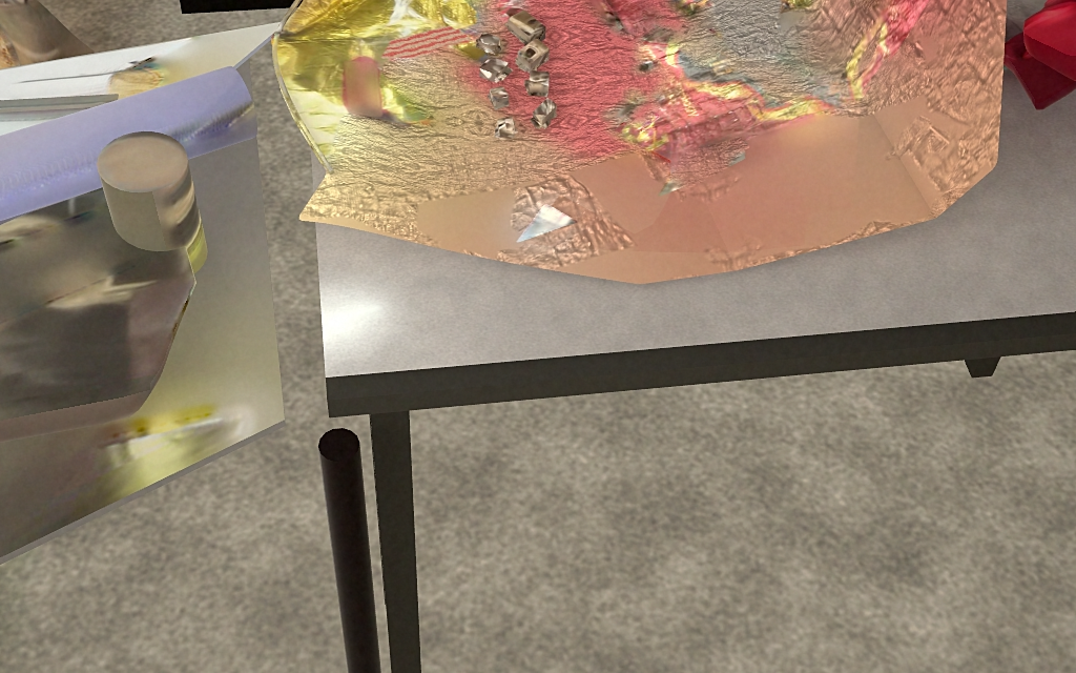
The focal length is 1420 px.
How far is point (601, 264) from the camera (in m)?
1.461
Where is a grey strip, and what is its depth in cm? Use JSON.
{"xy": [65, 103], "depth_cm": 160.2}
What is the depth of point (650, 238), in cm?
149.2
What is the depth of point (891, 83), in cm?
156.8
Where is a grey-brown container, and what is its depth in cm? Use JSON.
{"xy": [152, 216], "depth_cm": 140.8}
